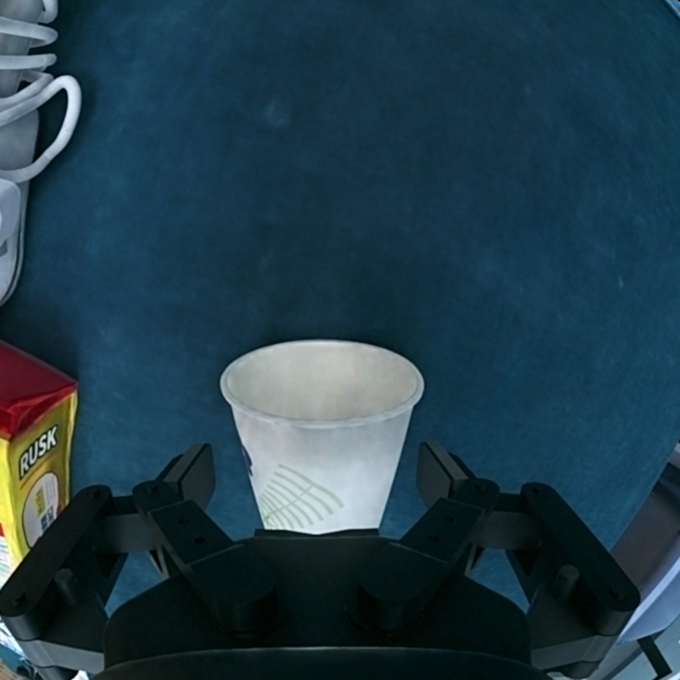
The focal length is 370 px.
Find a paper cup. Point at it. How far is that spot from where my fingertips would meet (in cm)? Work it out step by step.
Where the fingertips would meet: at (315, 459), depth ~ 15.3 cm
Paper cup: at (320, 407), depth ~ 17.5 cm
Ahead = object depth - fingertip depth = 17.5 - 15.3 = 2.2 cm
Right of the fingertips ~ 0.2 cm
Down from the fingertips ~ -2.1 cm
Distance = sqrt(ahead**2 + right**2 + down**2) = sqrt(2.2**2 + 0.2**2 + (-2.1)**2) = 3.0 cm
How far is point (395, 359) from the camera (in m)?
0.148
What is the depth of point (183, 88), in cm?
12.0
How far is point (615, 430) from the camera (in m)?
0.186
